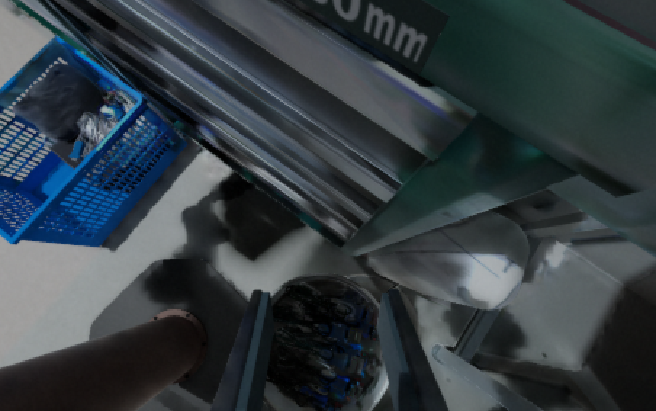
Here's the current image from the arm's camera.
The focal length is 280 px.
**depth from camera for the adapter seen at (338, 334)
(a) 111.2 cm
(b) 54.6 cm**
b

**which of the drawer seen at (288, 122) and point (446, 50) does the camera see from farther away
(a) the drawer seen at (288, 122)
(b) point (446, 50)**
a

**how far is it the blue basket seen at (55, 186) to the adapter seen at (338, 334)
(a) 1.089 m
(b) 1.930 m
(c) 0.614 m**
a

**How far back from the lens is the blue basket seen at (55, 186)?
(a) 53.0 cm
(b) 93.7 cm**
b

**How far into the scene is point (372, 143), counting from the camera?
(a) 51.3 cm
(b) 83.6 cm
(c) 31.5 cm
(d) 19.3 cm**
d

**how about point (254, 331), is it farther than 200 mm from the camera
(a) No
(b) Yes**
a

